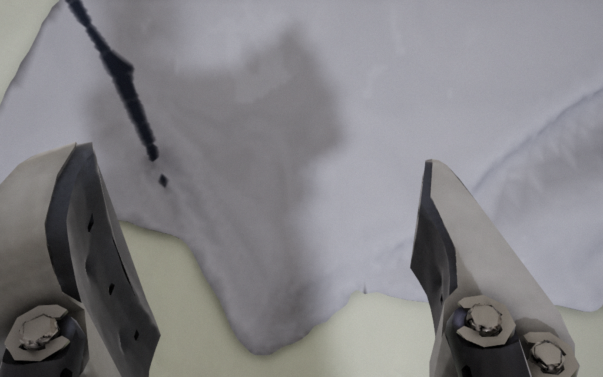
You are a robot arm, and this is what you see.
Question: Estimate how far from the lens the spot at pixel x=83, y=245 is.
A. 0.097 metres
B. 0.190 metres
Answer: A

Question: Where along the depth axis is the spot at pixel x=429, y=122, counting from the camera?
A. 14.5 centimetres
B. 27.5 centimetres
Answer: B

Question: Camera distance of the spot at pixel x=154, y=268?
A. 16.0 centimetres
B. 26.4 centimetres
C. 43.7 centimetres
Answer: B

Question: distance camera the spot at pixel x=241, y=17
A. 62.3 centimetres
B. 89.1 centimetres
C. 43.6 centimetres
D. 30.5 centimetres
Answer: D

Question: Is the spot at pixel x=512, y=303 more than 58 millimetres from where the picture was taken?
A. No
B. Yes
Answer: B

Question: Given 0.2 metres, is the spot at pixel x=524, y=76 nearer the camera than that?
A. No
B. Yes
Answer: A

